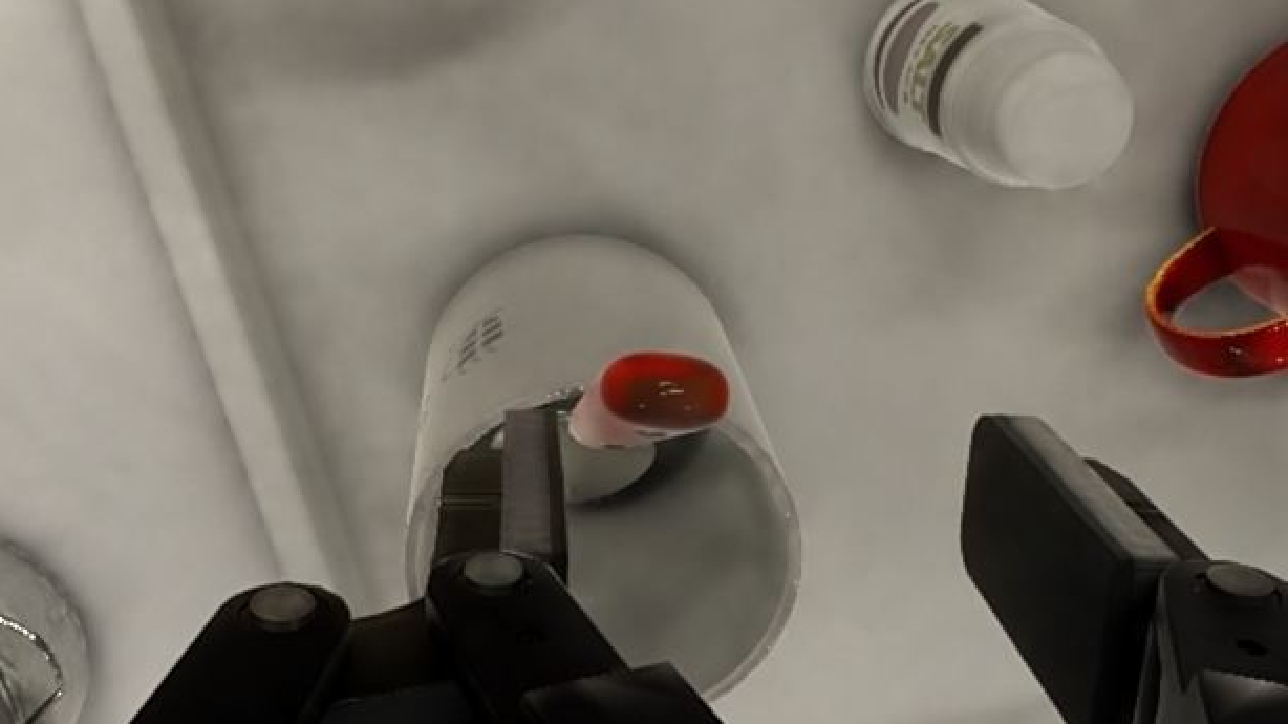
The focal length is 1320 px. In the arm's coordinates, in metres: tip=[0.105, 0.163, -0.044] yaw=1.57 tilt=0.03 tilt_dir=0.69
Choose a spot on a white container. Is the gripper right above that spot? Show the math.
White container: pixel (989, 72)
Where the gripper would land: (727, 407)
Offset right in the picture ≈ 0.072 m
Offset up in the picture ≈ 0.029 m
Picture right, in the arm's axes = (cos(yaw), sin(yaw)) = (cos(1.57), sin(1.57)) = (0.001, 1.000)
Picture up, in the arm's axes = (-sin(yaw), cos(yaw)) = (-1.000, 0.001)
Move = offset right × picture right + offset up × picture up = 0.072 × (0.001, 1.000) + 0.029 × (-1.000, 0.001) = (-0.029, 0.072) m
New position = tip + move = (0.105, 0.163) + (-0.029, 0.072) = (0.076, 0.235) m
Length of the move = √((-0.029)² + 0.072²) = 0.078 m
Lined up (within 0.02 m)? 0.078 ≥ 0.02, so no
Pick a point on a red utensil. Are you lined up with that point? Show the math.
Red utensil: pixel (655, 391)
Where the gripper would land: (727, 407)
Offset right in the picture ≈ -0.011 m
Offset up in the picture ≈ 0.004 m
Picture right, in the arm's axes = (cos(yaw), sin(yaw)) = (cos(1.57), sin(1.57)) = (0.001, 1.000)
Picture up, in the arm's axes = (-sin(yaw), cos(yaw)) = (-1.000, 0.001)
Move = offset right × picture right + offset up × picture up = -0.011 × (0.001, 1.000) + 0.004 × (-1.000, 0.001) = (-0.004, -0.011) m
New position = tip + move = (0.105, 0.163) + (-0.004, -0.011) = (0.101, 0.152) m
Length of the move = √((-0.004)² + (-0.011)²) = 0.012 m
Lined up (within 0.02 m)? 0.012 < 0.02, so yes
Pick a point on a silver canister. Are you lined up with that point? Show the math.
Silver canister: pixel (19, 670)
Where the gripper would land: (727, 407)
Offset right in the picture ≈ -0.154 m
Offset up in the picture ≈ -0.136 m
Picture right, in the arm's axes = (cos(yaw), sin(yaw)) = (cos(1.57), sin(1.57)) = (0.001, 1.000)
Picture up, in the arm's axes = (-sin(yaw), cos(yaw)) = (-1.000, 0.001)
Move = offset right × picture right + offset up × picture up = -0.154 × (0.001, 1.000) + (-0.136) × (-1.000, 0.001) = (0.136, -0.154) m
New position = tip + move = (0.105, 0.163) + (0.136, -0.154) = (0.241, 0.009) m
Length of the move = √(0.136² + (-0.154)²) = 0.205 m
Lined up (within 0.02 m)? 0.205 ≥ 0.02, so no
